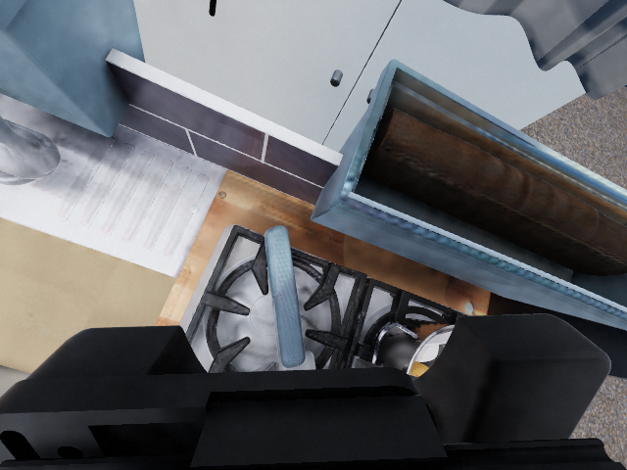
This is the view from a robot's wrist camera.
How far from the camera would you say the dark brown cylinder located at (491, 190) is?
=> ~0.158 m
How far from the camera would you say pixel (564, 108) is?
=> ~1.220 m
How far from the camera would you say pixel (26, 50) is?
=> ~0.119 m
